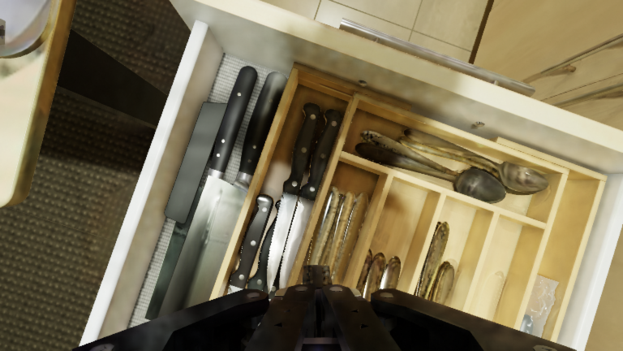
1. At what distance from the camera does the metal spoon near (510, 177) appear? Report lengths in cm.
34.4 cm.
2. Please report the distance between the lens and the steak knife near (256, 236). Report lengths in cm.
33.1 cm.
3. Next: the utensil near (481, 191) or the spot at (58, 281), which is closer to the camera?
The utensil near (481, 191).
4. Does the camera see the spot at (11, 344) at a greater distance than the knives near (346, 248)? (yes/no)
Yes.
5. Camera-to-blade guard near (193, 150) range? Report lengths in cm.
33.1 cm.
